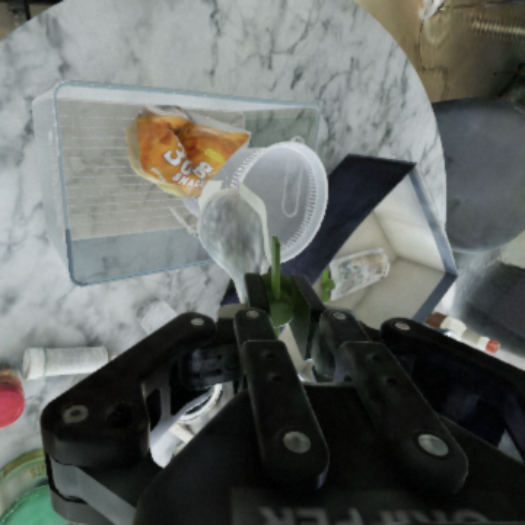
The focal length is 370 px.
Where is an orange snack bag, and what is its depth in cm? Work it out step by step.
Pixel: (161, 136)
Endpoints: (124, 129), (220, 168)
Span in the image = √((220 - 124)² + (168 - 129)²) = 104 px
Actual span ≈ 10.2 cm
Distance = focal length · actual span / span in the image = 370 · 10.2 / 104 = 36.3 cm
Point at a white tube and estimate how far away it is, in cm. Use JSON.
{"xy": [70, 363], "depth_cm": 42.1}
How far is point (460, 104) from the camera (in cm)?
93.1
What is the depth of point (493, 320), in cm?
165.1
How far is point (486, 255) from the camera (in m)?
1.681
